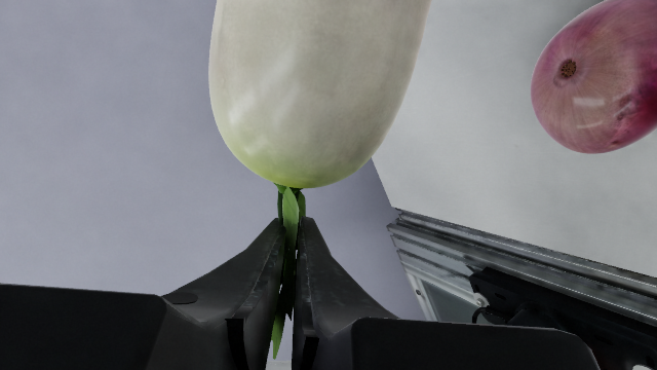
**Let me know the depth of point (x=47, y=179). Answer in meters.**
About 0.460 meters

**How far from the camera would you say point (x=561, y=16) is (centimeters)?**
About 26.9 centimeters

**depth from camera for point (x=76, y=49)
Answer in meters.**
About 0.459 meters

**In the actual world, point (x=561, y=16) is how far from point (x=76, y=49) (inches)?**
About 18.9 inches

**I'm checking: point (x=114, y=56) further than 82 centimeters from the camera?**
No

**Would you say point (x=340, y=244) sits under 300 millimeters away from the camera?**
No

